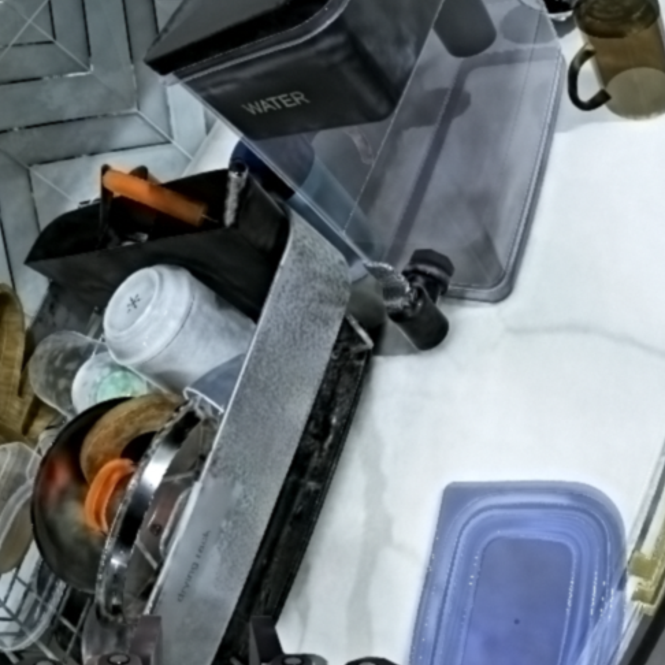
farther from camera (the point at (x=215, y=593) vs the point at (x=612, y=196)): The point at (x=612, y=196).
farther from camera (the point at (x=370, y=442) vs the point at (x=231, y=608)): The point at (x=370, y=442).
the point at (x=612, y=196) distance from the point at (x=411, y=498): 10.1in.
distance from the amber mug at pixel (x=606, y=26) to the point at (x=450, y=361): 10.4in.
